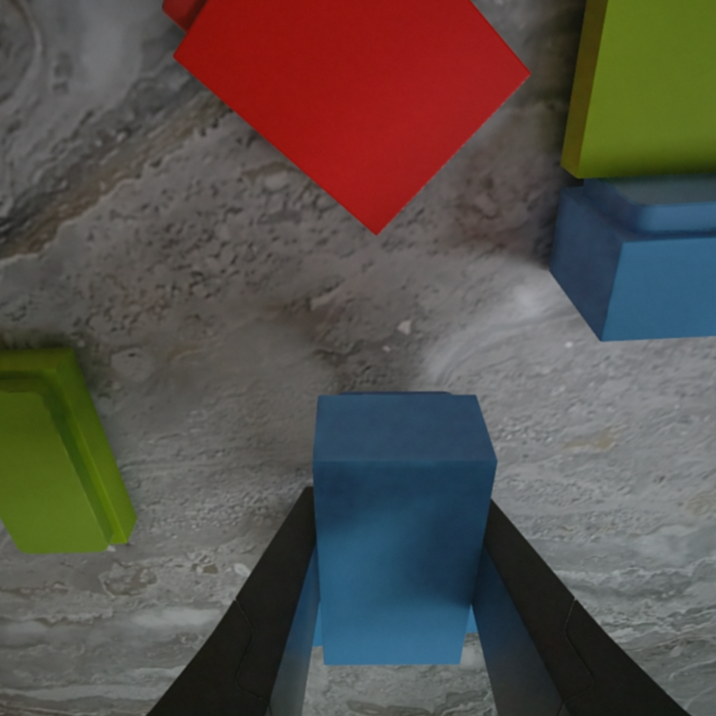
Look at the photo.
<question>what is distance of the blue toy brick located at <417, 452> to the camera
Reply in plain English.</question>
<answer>From where the picture was taken, the blue toy brick located at <417, 452> is about 0.095 metres away.</answer>
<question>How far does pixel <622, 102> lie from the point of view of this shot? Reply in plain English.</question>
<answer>Seen from the camera, pixel <622, 102> lies at a depth of 0.094 metres.</answer>
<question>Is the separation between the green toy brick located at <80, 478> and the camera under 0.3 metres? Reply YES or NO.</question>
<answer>YES</answer>
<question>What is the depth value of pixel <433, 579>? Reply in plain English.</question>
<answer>Pixel <433, 579> is at a depth of 0.110 metres.</answer>
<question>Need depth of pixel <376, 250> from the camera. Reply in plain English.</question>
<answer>The camera sees pixel <376, 250> at a depth of 0.124 metres.</answer>
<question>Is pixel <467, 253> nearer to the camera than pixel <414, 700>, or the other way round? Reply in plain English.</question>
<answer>Of pixel <414, 700> and pixel <467, 253>, the camera is closer to pixel <467, 253>.</answer>
